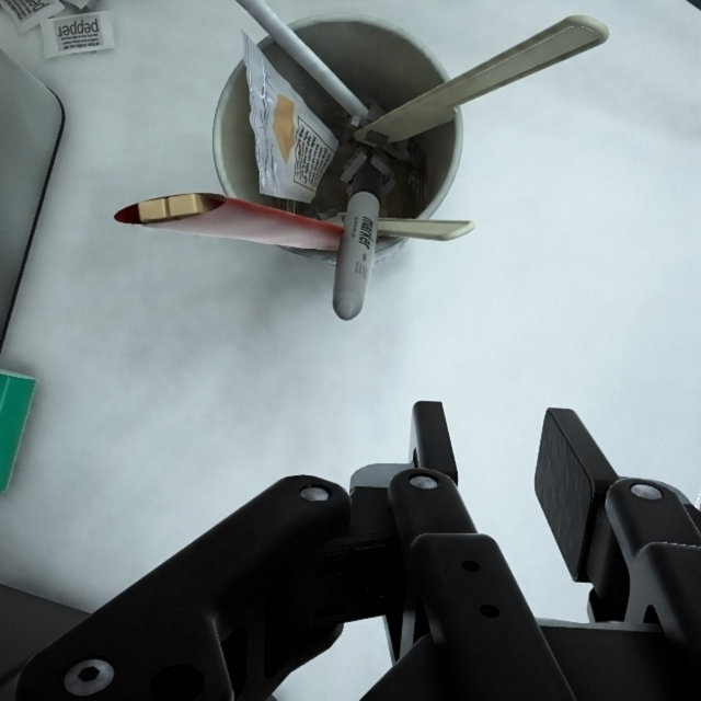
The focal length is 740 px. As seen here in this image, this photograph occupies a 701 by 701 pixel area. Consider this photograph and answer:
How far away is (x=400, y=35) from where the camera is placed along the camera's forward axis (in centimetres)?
26.4

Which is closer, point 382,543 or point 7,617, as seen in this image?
point 382,543

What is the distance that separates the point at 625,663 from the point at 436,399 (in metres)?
0.28

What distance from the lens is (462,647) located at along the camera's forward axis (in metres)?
0.08

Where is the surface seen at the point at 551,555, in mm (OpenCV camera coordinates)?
(98, 100, 359)

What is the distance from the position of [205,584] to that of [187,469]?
28.8 cm

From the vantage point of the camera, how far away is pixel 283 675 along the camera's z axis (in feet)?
0.38

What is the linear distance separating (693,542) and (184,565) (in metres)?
0.07

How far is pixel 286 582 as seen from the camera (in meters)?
0.12

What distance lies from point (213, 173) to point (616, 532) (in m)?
0.32

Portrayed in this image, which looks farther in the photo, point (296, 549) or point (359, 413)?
point (359, 413)

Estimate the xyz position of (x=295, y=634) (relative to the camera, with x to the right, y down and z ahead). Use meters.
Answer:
(-0.009, 0.047, 0.121)

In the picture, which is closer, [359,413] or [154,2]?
[359,413]

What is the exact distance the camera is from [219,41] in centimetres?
39.0

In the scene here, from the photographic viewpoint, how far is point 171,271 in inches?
15.08

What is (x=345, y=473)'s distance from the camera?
36.9cm

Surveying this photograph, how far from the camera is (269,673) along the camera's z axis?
4.43 inches
